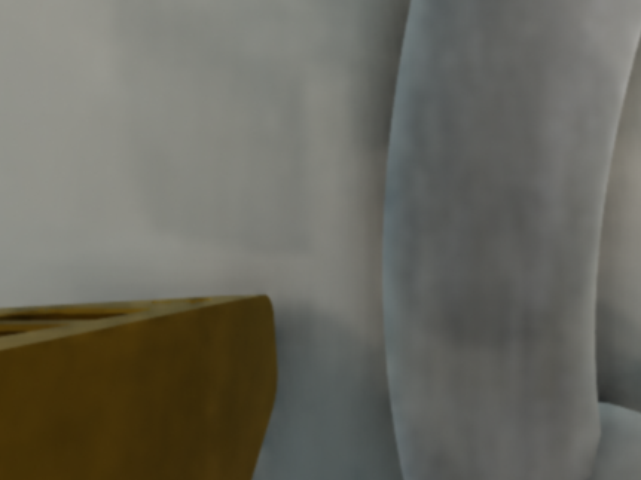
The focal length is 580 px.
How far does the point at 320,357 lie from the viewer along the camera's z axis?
0.11 meters

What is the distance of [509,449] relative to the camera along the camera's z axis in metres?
0.07

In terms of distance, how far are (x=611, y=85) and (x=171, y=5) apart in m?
0.07

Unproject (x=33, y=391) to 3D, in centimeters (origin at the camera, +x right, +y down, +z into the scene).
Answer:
(-1.5, 0.8, 4.0)

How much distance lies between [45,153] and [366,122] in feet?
0.17

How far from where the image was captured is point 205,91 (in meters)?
0.10

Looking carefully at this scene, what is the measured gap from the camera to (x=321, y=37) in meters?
0.09

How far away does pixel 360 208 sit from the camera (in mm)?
96

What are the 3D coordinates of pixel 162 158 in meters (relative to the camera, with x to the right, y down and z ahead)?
(-0.023, -0.014, 0.100)

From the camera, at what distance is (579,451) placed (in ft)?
0.24

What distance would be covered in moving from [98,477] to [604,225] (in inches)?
2.91

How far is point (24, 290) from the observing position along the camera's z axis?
0.11 metres

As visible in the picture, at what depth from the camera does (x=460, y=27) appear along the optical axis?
0.186 ft

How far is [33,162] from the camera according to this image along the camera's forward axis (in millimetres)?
105

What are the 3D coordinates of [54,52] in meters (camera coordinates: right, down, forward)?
(-0.039, -0.030, 0.098)
